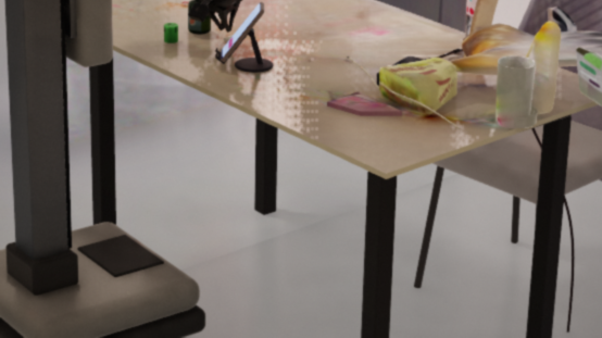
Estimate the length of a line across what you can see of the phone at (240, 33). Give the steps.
Actual size ≈ 17.4 cm
Edge pixels: (220, 58), (264, 5)
Size in the image = √((264 − 220)² + (58 − 5)²) = 69 px
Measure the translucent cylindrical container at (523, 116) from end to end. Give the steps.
Actual size ≈ 16.9 cm
Edge pixels: (516, 56), (516, 128)
Size in the image = 128 − 56 = 72 px
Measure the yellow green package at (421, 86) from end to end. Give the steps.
Actual size ≈ 18.6 cm
Edge pixels: (379, 86), (456, 86)
Size in the image = 456 − 379 = 77 px
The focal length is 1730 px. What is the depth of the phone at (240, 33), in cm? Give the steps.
Distance = focal length × actual size / size in the image = 1730 × 17.4 / 69 = 436.3 cm
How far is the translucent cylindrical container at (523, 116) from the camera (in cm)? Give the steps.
Distance = focal length × actual size / size in the image = 1730 × 16.9 / 72 = 406.1 cm
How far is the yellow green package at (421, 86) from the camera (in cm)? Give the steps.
Distance = focal length × actual size / size in the image = 1730 × 18.6 / 77 = 417.9 cm
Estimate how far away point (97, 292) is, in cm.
436.6
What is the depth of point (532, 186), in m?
4.470
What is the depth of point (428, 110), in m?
4.077
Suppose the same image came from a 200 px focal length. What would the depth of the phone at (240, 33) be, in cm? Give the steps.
Distance = focal length × actual size / size in the image = 200 × 17.4 / 69 = 50.4 cm
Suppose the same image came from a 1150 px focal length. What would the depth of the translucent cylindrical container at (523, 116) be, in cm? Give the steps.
Distance = focal length × actual size / size in the image = 1150 × 16.9 / 72 = 269.9 cm
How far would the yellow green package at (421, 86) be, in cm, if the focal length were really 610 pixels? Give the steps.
Distance = focal length × actual size / size in the image = 610 × 18.6 / 77 = 147.4 cm
